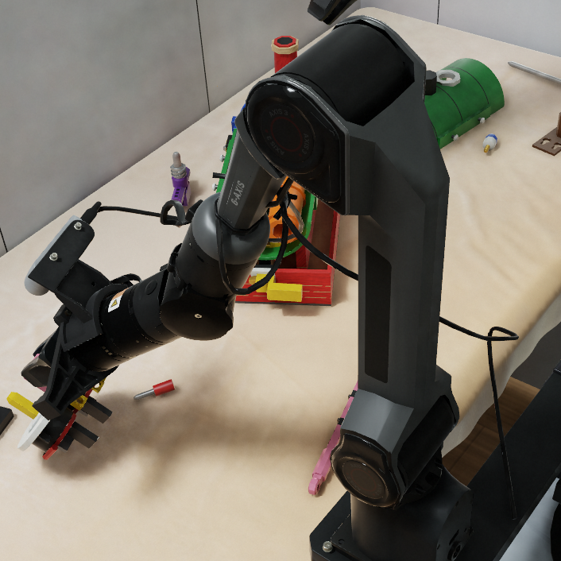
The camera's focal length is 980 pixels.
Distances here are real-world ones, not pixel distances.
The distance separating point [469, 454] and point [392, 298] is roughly 1.34 metres.
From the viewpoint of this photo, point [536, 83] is 1.49 metres away.
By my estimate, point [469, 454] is 1.89 metres from the camera.
